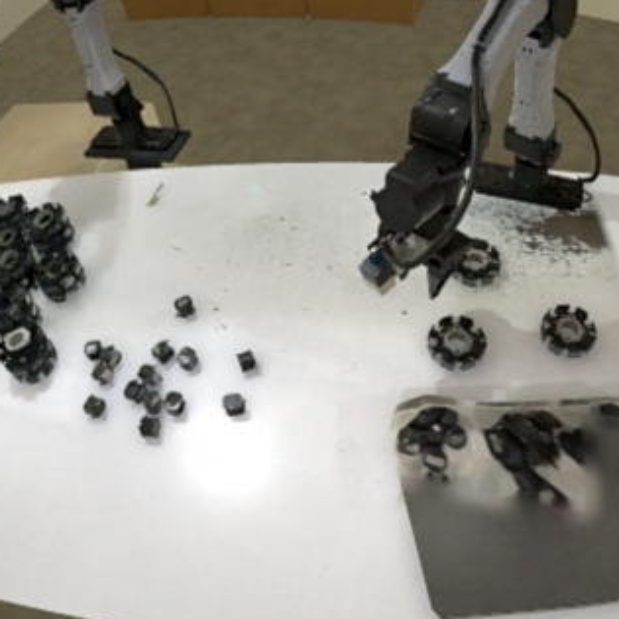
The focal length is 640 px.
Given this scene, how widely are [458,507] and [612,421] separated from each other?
249 millimetres

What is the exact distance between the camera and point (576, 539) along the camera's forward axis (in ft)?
2.233

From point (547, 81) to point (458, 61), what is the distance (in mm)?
243

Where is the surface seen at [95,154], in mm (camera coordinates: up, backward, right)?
(339, -1291, -456)

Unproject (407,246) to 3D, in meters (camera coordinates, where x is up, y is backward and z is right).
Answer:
(0.078, -0.772, 0.119)

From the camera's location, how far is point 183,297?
0.989 m

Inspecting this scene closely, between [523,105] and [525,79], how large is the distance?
0.051 m

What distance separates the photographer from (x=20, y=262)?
1039mm

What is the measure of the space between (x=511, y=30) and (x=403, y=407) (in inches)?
19.55

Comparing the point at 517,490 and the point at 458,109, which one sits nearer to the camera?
the point at 458,109

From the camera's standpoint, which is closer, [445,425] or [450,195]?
[450,195]

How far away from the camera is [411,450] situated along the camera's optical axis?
0.783 m

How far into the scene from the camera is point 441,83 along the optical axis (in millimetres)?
675

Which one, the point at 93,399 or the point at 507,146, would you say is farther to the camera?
the point at 507,146

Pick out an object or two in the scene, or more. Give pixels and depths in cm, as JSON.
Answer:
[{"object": "grey rectangular slab", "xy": [537, 472], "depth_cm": 74.1}]

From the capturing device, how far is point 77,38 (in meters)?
1.063

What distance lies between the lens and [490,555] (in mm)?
682

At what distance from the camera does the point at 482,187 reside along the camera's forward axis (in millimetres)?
1071
